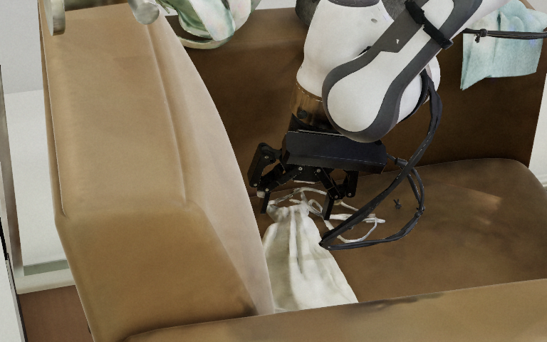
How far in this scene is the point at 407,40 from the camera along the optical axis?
1357 mm

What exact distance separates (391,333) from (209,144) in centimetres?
28.8

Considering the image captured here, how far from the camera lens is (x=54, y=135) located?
1188 millimetres

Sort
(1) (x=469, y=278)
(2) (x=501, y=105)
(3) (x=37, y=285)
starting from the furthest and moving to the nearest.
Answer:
(3) (x=37, y=285) > (2) (x=501, y=105) > (1) (x=469, y=278)

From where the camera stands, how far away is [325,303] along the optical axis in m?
1.526

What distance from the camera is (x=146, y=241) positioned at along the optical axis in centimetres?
112.3

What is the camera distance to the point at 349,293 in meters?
1.563

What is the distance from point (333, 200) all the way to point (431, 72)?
0.890 feet

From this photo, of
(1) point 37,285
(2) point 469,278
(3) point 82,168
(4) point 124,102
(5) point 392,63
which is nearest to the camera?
(3) point 82,168

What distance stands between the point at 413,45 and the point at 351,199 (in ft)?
1.500

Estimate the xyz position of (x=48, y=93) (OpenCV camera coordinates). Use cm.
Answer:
(-23.9, -8.2, 126.2)

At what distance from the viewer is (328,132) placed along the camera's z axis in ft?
5.147

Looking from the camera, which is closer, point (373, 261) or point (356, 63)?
point (356, 63)

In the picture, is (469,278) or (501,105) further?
(501,105)

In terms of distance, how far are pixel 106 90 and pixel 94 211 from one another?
0.656 ft

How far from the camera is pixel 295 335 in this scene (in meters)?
1.177

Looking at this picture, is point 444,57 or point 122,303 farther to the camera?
point 444,57

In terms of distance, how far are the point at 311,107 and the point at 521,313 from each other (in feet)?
1.477

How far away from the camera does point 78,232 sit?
1.102 meters

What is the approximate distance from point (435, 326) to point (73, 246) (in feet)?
1.212

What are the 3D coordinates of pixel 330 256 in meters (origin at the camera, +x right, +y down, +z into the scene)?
(0.078, 0.117, 1.623)

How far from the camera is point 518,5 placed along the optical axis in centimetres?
172.2

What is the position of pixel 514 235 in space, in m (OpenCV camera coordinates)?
(0.340, 0.091, 1.676)
